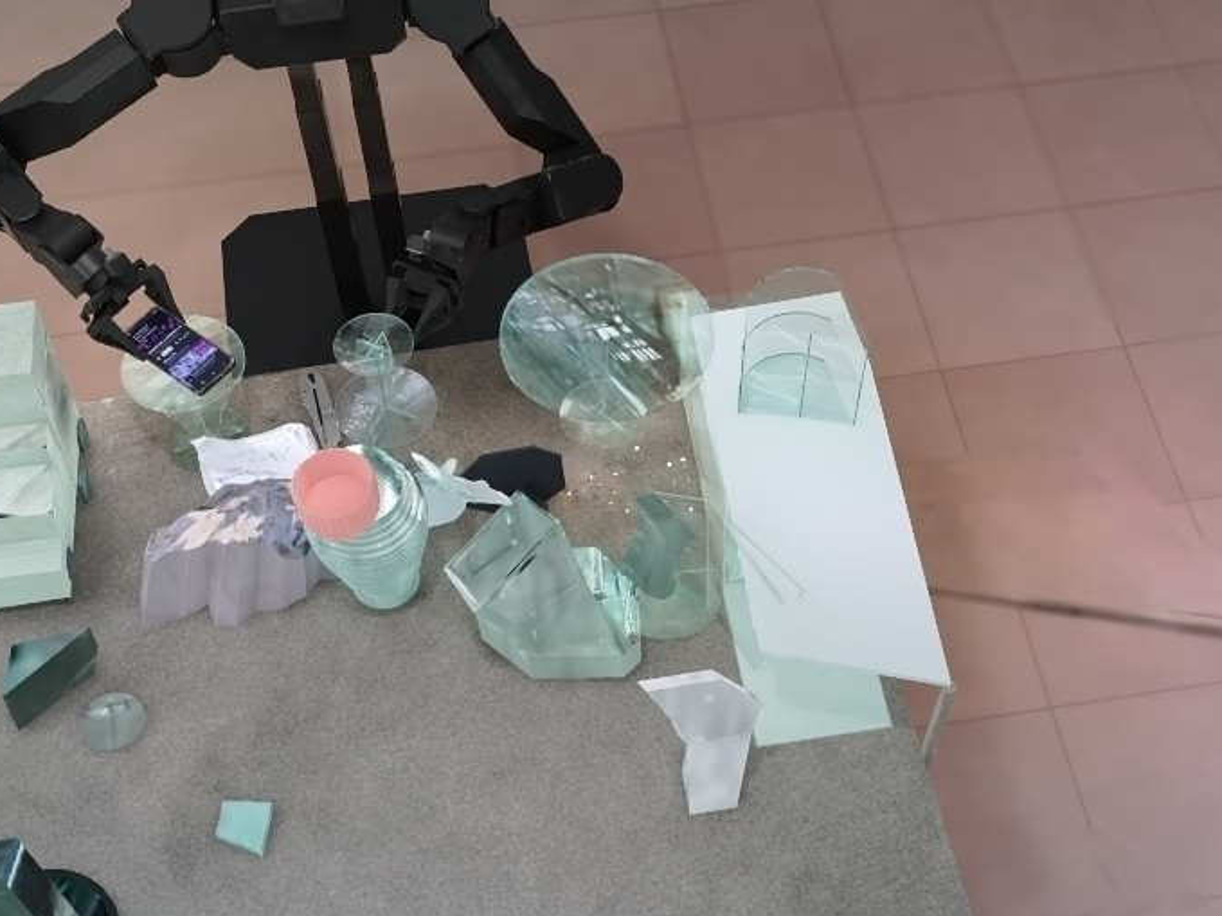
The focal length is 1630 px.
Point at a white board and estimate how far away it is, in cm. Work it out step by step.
Pixel: (850, 529)
Edges: (739, 563), (908, 519)
Size in the image = √((908 − 739)² + (563 − 519)²) = 175 px
Real size ≈ 22.5 cm
Depth = focal length × real size / size in the image = 1630 × 22.5 / 175 = 209.6 cm
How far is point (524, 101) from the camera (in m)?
2.503
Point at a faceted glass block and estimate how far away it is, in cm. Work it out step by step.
Pixel: (522, 551)
Edges: (475, 534), (626, 672)
Size in the image = √((626 − 475)² + (672 − 534)²) = 205 px
Real size ≈ 27.3 cm
Depth = focal length × real size / size in the image = 1630 × 27.3 / 205 = 217.1 cm
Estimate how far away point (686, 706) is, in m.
1.925
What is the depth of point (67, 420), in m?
2.264
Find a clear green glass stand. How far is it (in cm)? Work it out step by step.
Pixel: (389, 396)
Edges: (383, 313), (387, 448)
Size in the image = √((387 − 383)² + (448 − 313)²) = 135 px
Real size ≈ 19.8 cm
Depth = focal length × real size / size in the image = 1630 × 19.8 / 135 = 239.1 cm
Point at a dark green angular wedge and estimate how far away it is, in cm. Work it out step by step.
Pixel: (45, 679)
Edges: (3, 698), (91, 630)
Size in the image = √((91 − 3)² + (698 − 630)²) = 111 px
Real size ≈ 13.5 cm
Depth = focal length × real size / size in the image = 1630 × 13.5 / 111 = 198.2 cm
